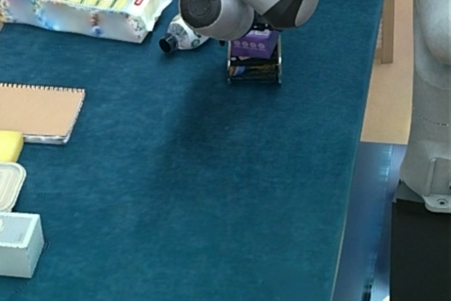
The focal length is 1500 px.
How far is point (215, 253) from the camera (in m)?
2.304
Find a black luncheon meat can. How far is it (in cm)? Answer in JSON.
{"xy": [240, 66], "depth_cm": 264.3}
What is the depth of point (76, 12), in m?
2.805
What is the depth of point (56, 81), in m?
2.707
